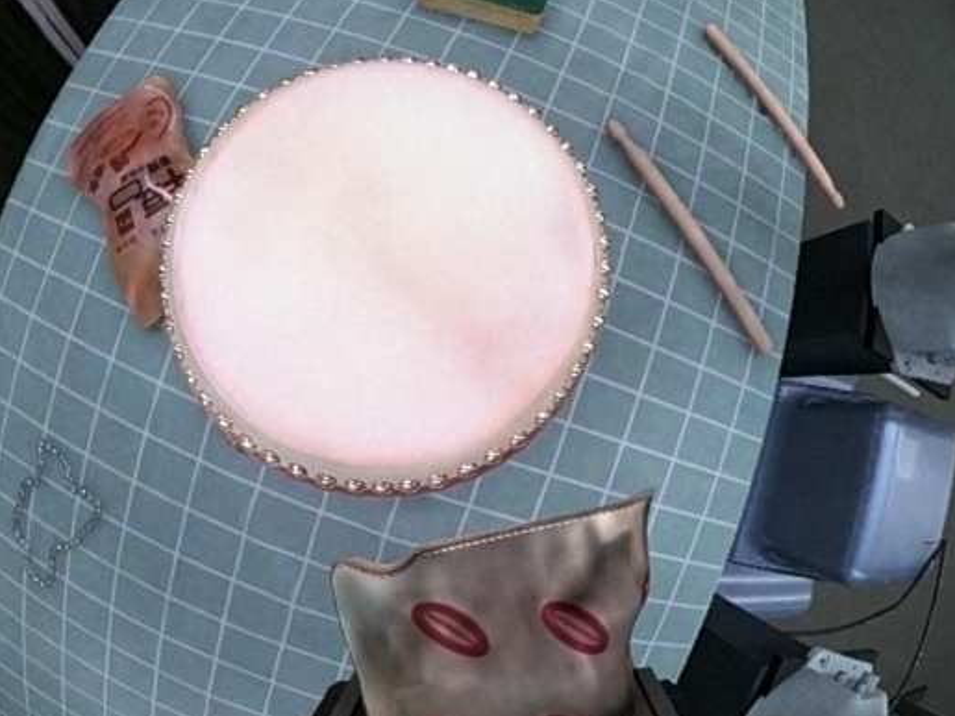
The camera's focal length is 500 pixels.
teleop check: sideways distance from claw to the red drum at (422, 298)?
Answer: That's 3.3 centimeters left.
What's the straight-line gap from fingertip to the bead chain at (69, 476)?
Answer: The bead chain is 35.3 centimeters away.
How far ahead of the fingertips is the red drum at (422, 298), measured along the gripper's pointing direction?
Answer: 6.0 centimeters from the fingertips.
